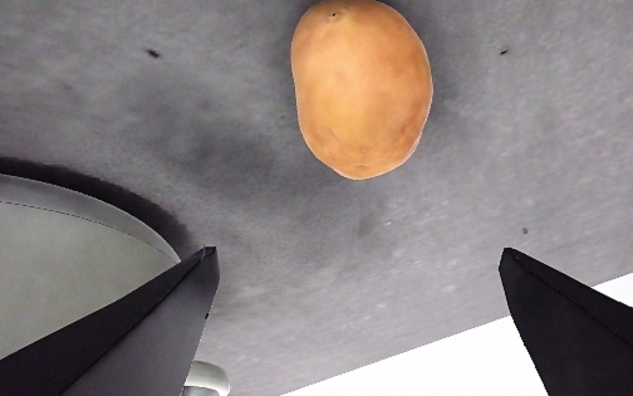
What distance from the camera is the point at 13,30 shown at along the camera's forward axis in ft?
0.664

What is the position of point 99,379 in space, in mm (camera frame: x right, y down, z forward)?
(-39, 33, 91)

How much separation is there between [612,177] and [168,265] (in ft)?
1.187

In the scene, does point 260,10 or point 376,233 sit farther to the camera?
point 376,233

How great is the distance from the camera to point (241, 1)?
21.1 centimetres

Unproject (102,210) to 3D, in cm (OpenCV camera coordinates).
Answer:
(-11.1, 0.7, 26.1)

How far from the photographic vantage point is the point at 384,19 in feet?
0.635

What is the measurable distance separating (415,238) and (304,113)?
0.774 ft

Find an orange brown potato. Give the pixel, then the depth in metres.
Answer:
[335, 40], 0.189 metres

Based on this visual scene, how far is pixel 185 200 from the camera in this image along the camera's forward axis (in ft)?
1.028

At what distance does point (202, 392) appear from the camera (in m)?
0.262

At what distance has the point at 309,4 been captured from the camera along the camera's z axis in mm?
218

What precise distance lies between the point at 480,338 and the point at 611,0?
1.797 feet

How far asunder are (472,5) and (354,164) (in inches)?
3.73

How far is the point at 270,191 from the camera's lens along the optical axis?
324 millimetres

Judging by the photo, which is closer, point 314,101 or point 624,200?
point 314,101

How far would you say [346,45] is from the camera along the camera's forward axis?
18.8 centimetres

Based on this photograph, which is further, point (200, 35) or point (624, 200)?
point (624, 200)
